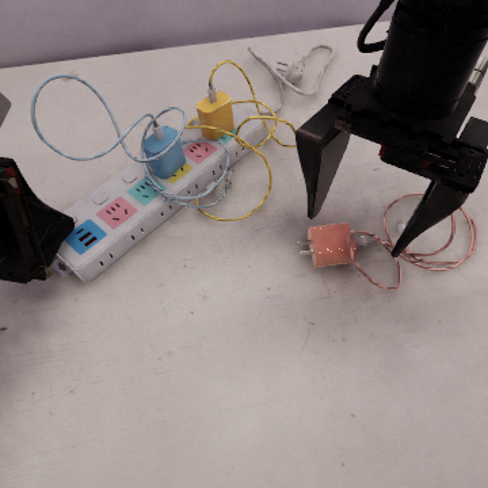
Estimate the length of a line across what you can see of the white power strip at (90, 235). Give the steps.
True size ≈ 13.7 cm
Edges: (53, 266), (151, 187)
Size in the image = √((151 − 53)² + (266 − 187)²) = 126 px
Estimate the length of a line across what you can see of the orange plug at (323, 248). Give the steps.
True size ≈ 4.3 cm
Edges: (321, 225), (326, 265)
Size in the image = √((326 − 321)² + (265 − 225)²) = 40 px
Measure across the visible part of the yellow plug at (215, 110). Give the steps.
True size ≈ 5.0 cm
Edges: (199, 100), (234, 122)
Size in the image = √((234 − 199)² + (122 − 100)²) = 41 px
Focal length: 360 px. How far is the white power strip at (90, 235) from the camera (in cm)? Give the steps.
Distance from the camera = focal length × true size / size in the image = 360 × 13.7 / 126 = 39.1 cm
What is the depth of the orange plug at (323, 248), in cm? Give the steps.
Distance from the camera = focal length × true size / size in the image = 360 × 4.3 / 40 = 38.7 cm
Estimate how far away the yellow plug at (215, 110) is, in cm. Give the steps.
Distance from the camera = focal length × true size / size in the image = 360 × 5.0 / 41 = 43.9 cm
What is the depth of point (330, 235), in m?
0.38
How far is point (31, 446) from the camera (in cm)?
30.4
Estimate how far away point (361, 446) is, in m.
0.30
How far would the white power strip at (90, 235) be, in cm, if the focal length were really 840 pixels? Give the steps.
Distance from the camera = focal length × true size / size in the image = 840 × 13.7 / 126 = 91.3 cm
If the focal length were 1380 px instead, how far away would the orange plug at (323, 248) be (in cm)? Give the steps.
Distance from the camera = focal length × true size / size in the image = 1380 × 4.3 / 40 = 148.3 cm
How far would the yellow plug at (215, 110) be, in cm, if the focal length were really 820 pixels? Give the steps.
Distance from the camera = focal length × true size / size in the image = 820 × 5.0 / 41 = 100.0 cm
